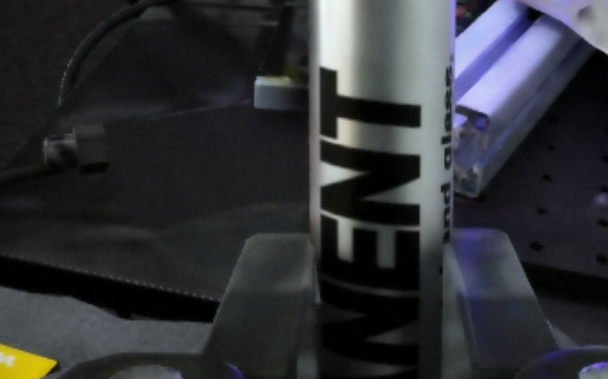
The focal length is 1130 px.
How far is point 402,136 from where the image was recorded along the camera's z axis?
0.092 metres

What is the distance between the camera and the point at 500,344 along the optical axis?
2.87 inches

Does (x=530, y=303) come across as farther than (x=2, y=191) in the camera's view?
No

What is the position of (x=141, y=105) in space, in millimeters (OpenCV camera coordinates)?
(-76, -39, 534)

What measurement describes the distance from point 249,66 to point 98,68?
7.4cm

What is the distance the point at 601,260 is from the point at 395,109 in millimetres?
367

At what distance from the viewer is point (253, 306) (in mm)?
82

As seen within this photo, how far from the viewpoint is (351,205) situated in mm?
94

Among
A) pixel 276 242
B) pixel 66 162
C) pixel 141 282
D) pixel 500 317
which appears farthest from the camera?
pixel 66 162

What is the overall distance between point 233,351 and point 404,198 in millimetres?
26

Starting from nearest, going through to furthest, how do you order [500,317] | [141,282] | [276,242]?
1. [500,317]
2. [276,242]
3. [141,282]

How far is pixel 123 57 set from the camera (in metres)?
0.572

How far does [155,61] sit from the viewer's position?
0.571 metres

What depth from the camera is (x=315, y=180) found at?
0.316 ft

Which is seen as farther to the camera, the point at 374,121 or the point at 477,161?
the point at 477,161

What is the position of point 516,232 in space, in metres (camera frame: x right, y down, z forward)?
(0.085, 0.017, 0.448)

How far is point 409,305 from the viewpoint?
0.311 feet

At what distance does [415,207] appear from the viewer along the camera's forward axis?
9.3cm

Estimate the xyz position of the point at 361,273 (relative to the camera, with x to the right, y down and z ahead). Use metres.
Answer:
(0.005, 0.007, 0.094)

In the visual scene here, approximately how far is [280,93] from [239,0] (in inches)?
4.73

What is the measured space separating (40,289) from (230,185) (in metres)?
0.091

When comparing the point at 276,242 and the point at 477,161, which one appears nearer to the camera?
the point at 276,242
